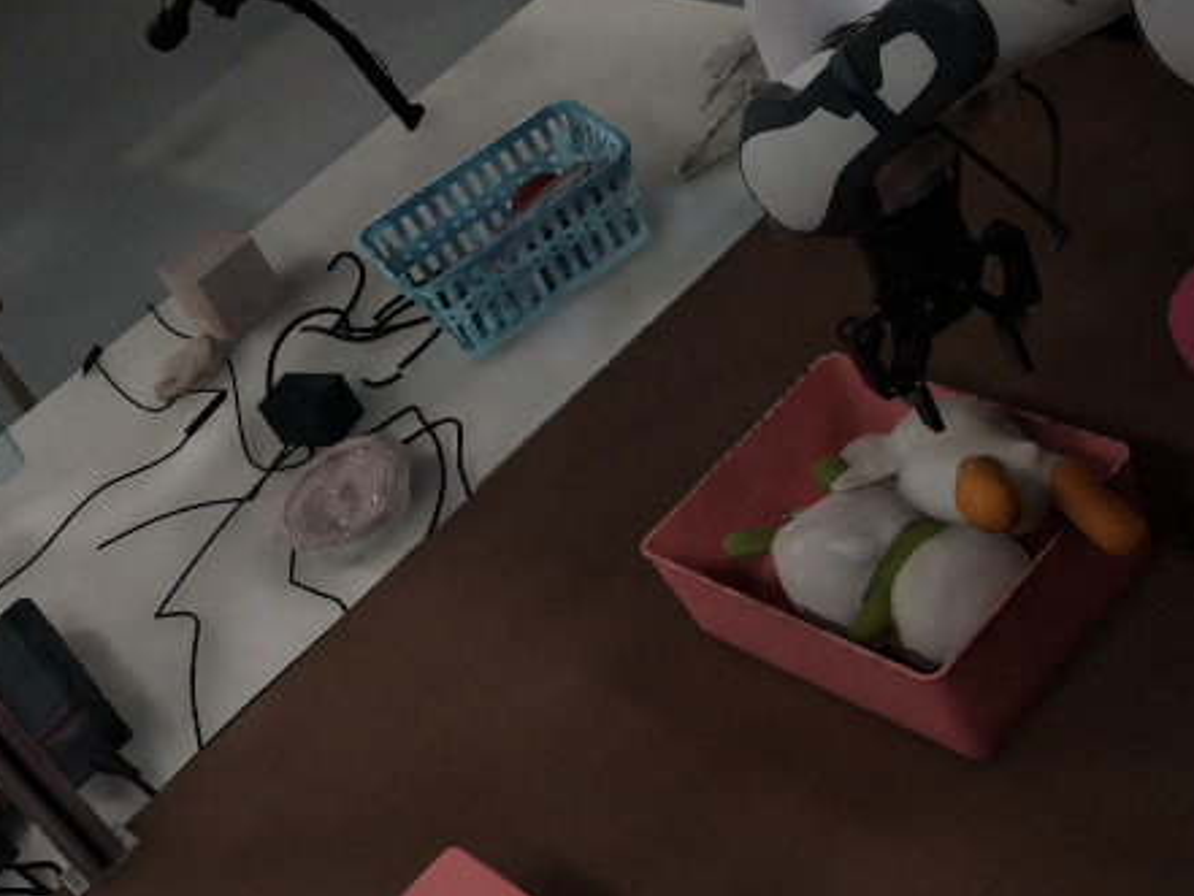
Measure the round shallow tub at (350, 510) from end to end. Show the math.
Real span ≈ 14.2 cm
Edge pixels: (281, 542), (411, 456)
Span in pixels = √((411 − 281)² + (542 − 456)²) = 156 px
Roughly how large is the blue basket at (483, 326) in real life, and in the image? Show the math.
Real span ≈ 26.3 cm
Edge pixels: (411, 299), (630, 147)
Span in pixels = √((630 − 411)² + (299 − 147)²) = 267 px
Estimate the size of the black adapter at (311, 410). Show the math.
Real span ≈ 10.3 cm
Edge pixels: (260, 410), (364, 410)
Span in pixels = 364 − 260 = 104 px
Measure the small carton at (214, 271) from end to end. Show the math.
Real span ≈ 12.2 cm
Edge pixels: (192, 241), (257, 327)
Span in pixels = √((257 − 192)² + (327 − 241)²) = 108 px
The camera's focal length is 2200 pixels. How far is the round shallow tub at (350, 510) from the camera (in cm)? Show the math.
Distance = focal length × real span ÷ span in pixels = 2200 × 14.2 ÷ 156 = 200.3 cm
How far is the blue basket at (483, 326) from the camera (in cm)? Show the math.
Distance = focal length × real span ÷ span in pixels = 2200 × 26.3 ÷ 267 = 216.7 cm
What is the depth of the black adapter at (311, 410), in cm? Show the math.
Distance = focal length × real span ÷ span in pixels = 2200 × 10.3 ÷ 104 = 217.9 cm
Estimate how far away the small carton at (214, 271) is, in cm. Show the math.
Distance = focal length × real span ÷ span in pixels = 2200 × 12.2 ÷ 108 = 248.5 cm
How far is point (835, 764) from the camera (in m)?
1.60
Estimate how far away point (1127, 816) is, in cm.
146.3
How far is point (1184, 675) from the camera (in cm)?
153.7
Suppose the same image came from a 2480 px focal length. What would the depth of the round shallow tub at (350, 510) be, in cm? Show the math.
Distance = focal length × real span ÷ span in pixels = 2480 × 14.2 ÷ 156 = 225.7 cm
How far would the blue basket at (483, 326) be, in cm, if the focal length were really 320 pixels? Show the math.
Distance = focal length × real span ÷ span in pixels = 320 × 26.3 ÷ 267 = 31.5 cm
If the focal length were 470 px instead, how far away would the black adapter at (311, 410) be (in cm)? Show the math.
Distance = focal length × real span ÷ span in pixels = 470 × 10.3 ÷ 104 = 46.5 cm
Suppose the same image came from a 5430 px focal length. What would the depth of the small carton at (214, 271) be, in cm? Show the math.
Distance = focal length × real span ÷ span in pixels = 5430 × 12.2 ÷ 108 = 613.4 cm
